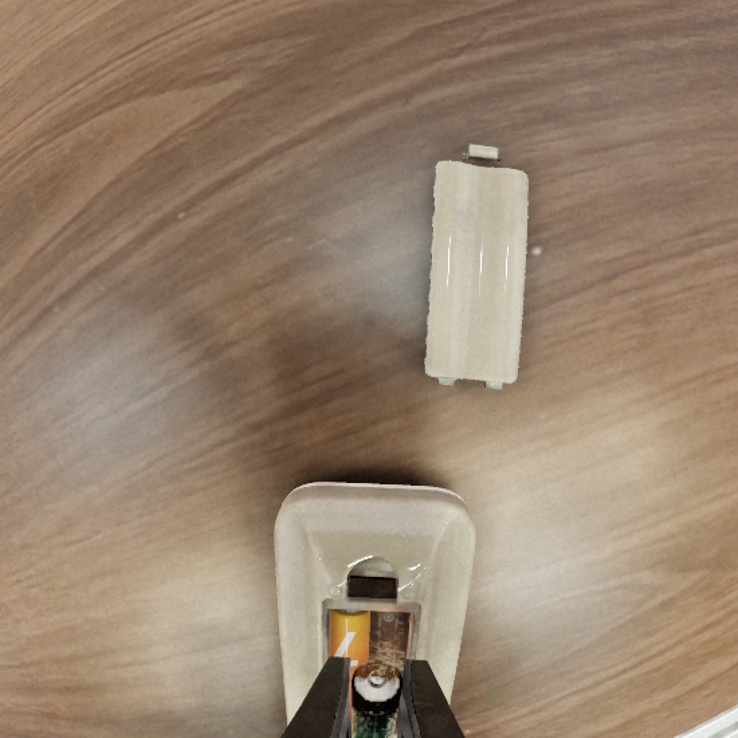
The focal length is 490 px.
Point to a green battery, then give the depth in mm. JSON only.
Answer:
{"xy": [371, 694], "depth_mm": 78}

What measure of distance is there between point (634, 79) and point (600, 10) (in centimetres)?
2.6

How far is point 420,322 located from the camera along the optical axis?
0.123 m

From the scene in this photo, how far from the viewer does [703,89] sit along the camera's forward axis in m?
0.114

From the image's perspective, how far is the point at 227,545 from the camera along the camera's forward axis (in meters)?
0.129

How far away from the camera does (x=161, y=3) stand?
11.6 cm

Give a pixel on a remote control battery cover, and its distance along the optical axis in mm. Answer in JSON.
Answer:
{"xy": [470, 291], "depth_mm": 119}

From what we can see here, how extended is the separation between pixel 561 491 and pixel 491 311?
0.053 m

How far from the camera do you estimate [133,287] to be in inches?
4.88

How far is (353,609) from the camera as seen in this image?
10.7 centimetres

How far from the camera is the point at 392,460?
0.126 meters

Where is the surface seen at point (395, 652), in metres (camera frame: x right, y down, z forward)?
(0.008, 0.077, 0.118)

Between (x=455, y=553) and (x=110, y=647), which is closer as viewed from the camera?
(x=455, y=553)

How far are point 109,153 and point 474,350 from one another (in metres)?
0.116

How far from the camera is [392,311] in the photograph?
12.3 cm

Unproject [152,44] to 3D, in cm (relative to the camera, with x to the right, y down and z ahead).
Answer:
(-6.2, -10.2, 11.8)

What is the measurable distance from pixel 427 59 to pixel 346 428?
10.4 cm
